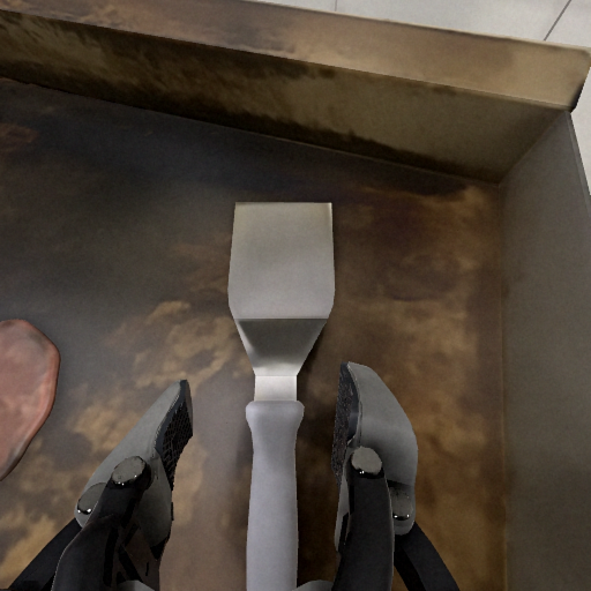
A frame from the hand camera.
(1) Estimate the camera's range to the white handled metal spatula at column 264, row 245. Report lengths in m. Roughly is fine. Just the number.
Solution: 0.27
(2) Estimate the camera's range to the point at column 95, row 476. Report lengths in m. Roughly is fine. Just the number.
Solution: 0.08
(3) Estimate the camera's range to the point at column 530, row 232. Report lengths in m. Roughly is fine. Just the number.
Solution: 0.23
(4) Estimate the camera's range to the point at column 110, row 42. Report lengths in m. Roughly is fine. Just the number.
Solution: 0.32
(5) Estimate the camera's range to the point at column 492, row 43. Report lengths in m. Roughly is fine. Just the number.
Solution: 0.24
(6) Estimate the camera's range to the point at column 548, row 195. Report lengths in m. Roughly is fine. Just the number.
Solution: 0.23
